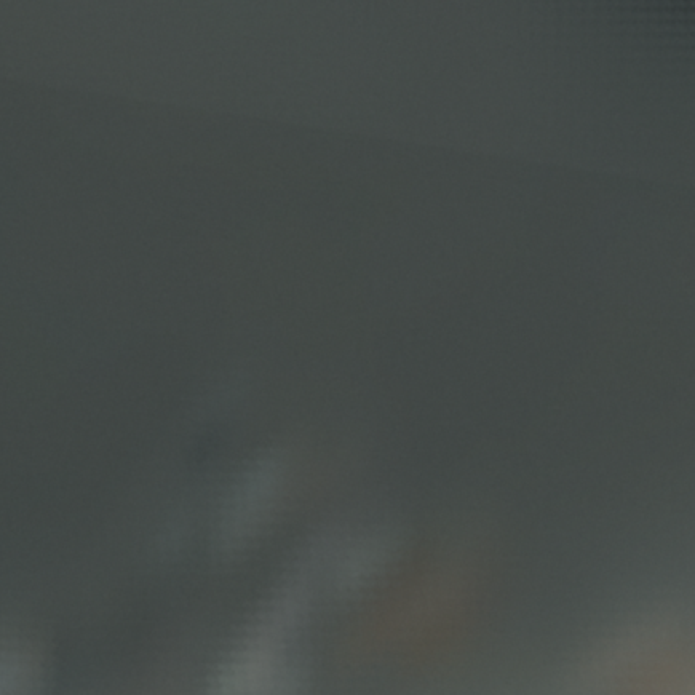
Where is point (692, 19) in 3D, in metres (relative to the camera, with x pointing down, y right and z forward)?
(-0.256, 0.271, 0.800)

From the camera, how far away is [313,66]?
75.6 cm

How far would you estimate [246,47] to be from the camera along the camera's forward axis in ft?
2.421

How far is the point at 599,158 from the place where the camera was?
848 millimetres

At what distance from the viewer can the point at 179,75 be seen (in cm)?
73.8

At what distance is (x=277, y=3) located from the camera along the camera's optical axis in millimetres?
727

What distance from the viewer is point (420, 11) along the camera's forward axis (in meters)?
0.751

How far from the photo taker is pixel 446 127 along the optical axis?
31.63 inches

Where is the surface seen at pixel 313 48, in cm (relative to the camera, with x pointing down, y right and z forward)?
(-21.8, -2.4, 74.9)

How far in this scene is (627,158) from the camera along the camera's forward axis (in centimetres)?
85.3

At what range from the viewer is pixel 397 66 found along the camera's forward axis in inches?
30.27

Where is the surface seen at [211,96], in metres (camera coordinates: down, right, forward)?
(-0.184, -0.099, 0.751)
